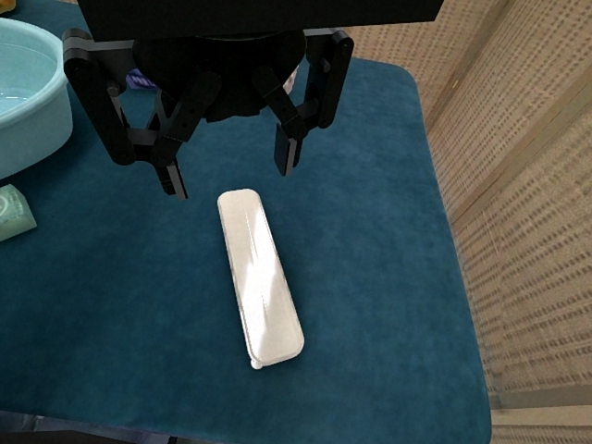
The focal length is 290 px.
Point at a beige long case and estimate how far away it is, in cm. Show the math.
Pixel: (242, 220)
Opposite edges: (234, 282), (283, 270)
Size in the image = sqrt((283 - 234)^2 + (282 - 270)^2) = 50 px
Actual size ≈ 5.2 cm
Distance = focal length * actual size / size in the image = 290 * 5.2 / 50 = 30.2 cm
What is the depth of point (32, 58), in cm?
40.1
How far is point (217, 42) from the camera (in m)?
0.130
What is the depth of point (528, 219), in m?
0.687
